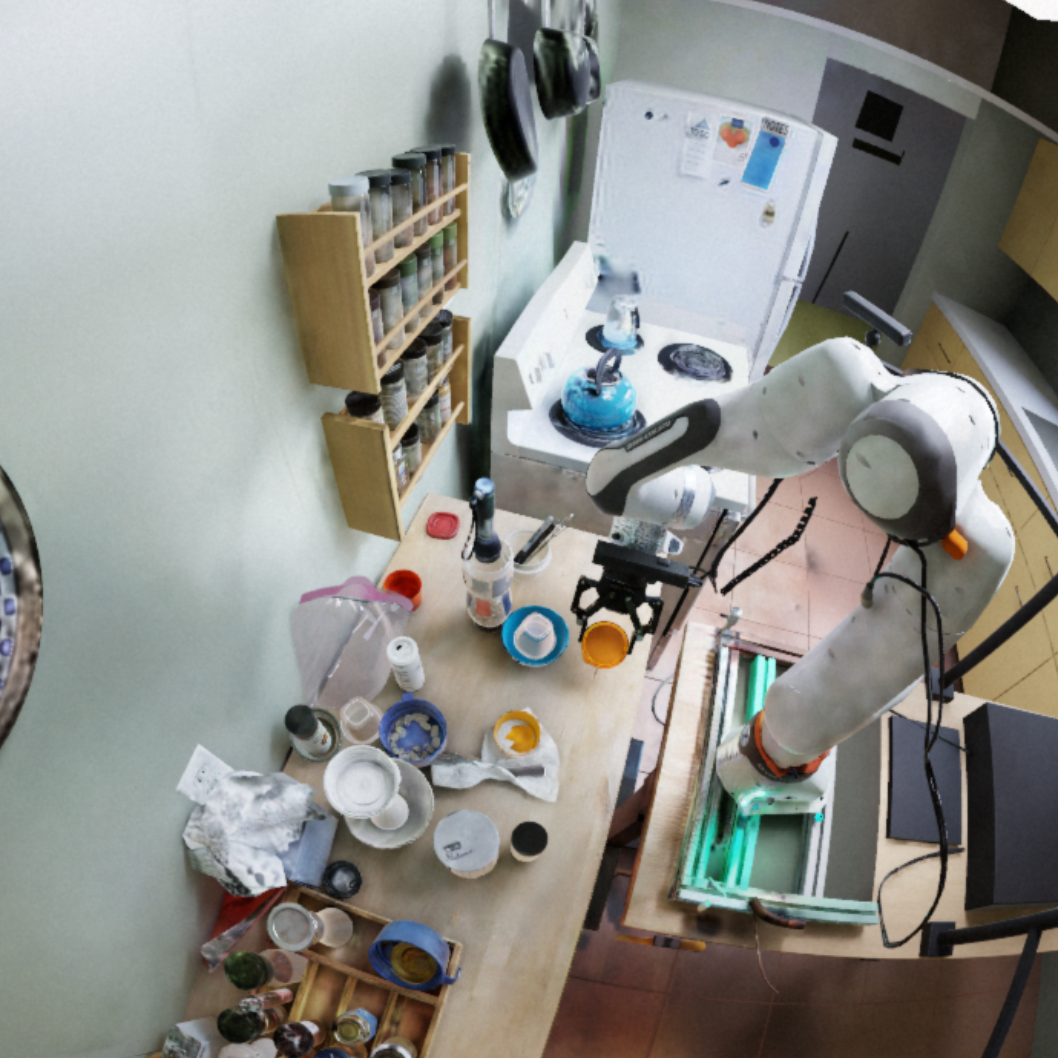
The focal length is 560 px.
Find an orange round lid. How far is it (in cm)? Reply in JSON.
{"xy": [603, 643], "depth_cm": 89.8}
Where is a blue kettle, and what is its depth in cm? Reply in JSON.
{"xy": [583, 397], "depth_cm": 128.0}
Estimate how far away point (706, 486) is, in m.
0.723
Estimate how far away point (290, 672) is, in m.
0.788
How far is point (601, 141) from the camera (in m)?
1.457
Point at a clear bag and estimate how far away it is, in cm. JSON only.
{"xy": [339, 658], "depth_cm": 80.7}
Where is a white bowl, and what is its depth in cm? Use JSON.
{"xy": [417, 782], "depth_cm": 78.7}
